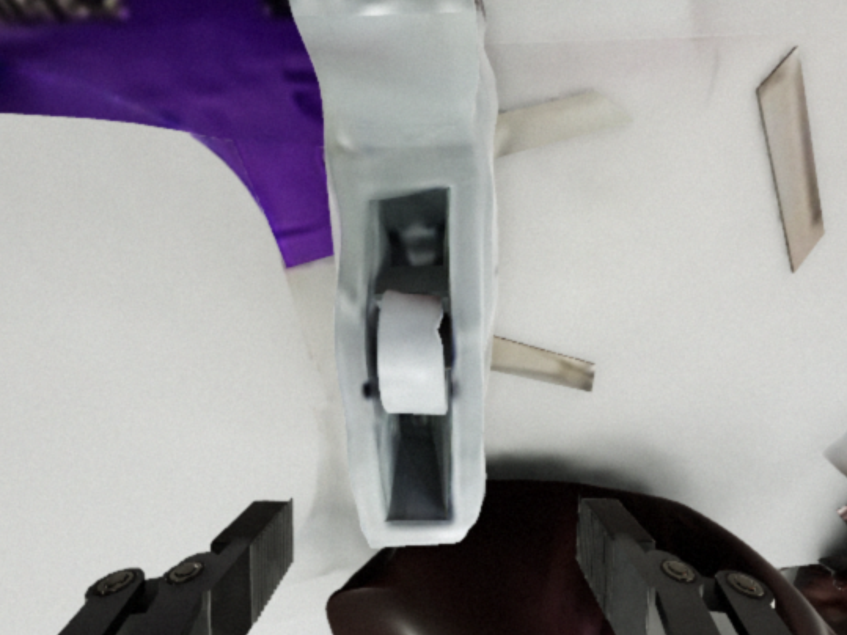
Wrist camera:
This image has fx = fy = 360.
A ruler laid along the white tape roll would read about 1.7in.
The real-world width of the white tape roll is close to 1.0in.
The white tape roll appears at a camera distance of 4.8in.
